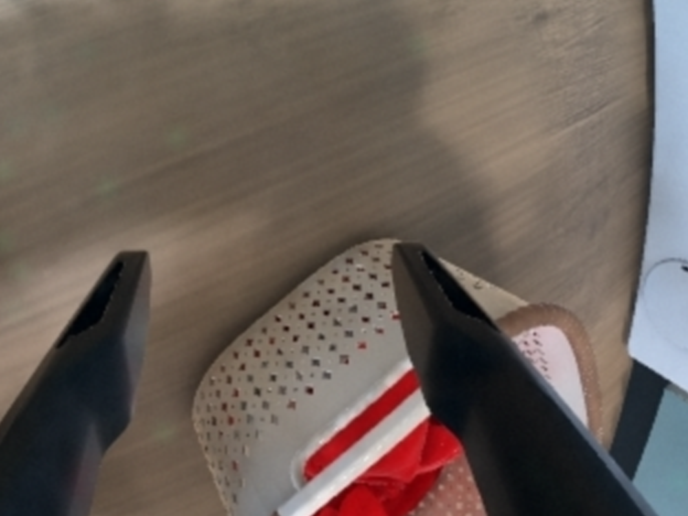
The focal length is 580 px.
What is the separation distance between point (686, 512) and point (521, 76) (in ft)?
2.180

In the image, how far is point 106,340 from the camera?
68 mm

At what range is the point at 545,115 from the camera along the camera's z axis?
43.7 cm

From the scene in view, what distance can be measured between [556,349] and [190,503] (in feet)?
0.939

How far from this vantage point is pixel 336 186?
0.355 metres

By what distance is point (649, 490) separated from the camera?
732mm

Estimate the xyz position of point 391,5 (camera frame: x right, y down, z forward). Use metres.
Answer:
(0.032, -0.150, 0.324)

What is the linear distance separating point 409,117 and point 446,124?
3.4 centimetres

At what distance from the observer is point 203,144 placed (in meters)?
0.298

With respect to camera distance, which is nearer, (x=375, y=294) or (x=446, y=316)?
(x=446, y=316)

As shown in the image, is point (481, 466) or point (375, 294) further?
point (375, 294)

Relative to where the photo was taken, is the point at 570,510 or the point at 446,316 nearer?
the point at 570,510

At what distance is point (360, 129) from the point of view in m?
0.348

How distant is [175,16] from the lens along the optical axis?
26.1 cm

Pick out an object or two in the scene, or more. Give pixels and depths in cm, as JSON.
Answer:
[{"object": "laundry basket", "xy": [283, 495], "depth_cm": 25.4}, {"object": "washing machine filter cover", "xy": [678, 312], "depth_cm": 57.5}]

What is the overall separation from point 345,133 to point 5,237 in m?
0.204

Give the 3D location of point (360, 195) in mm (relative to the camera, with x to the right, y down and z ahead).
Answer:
(11, -40, 368)

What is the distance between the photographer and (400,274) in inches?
3.75
